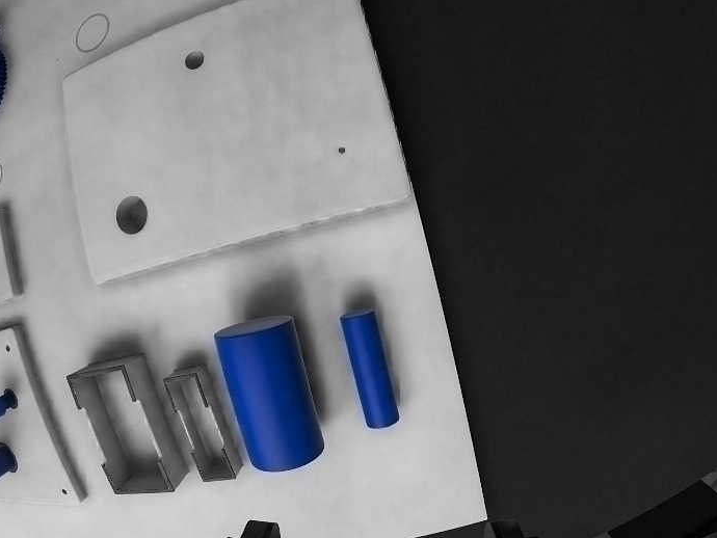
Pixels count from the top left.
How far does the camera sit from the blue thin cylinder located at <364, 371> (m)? About 0.173 m from the camera.
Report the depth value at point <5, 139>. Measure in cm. Roughly 18.6 cm from the viewpoint.
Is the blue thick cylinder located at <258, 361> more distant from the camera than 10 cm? yes
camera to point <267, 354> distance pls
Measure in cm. I'd estimate 15.6 cm.
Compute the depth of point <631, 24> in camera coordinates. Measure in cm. Roughly 17.3 cm from the viewpoint.
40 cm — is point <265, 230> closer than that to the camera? yes
